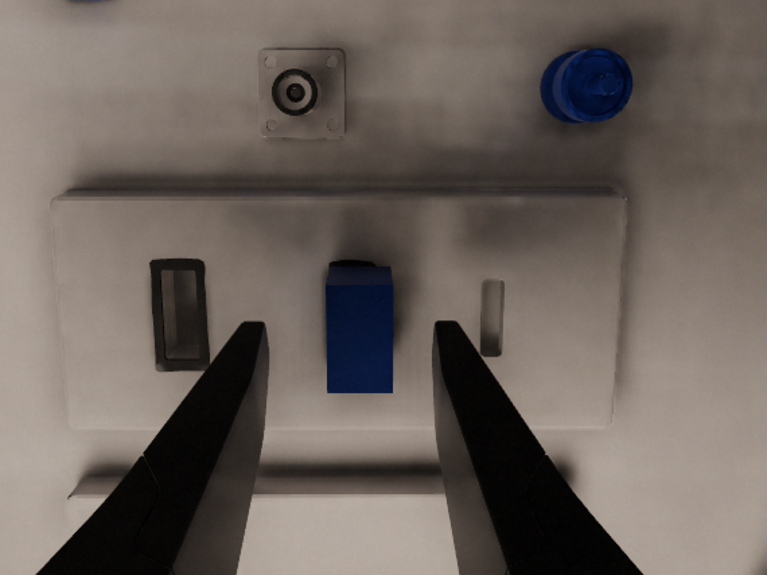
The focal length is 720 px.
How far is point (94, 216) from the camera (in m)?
0.145
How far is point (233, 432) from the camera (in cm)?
10.8
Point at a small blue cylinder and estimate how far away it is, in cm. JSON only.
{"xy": [594, 82], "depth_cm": 13.0}
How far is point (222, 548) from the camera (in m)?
0.108
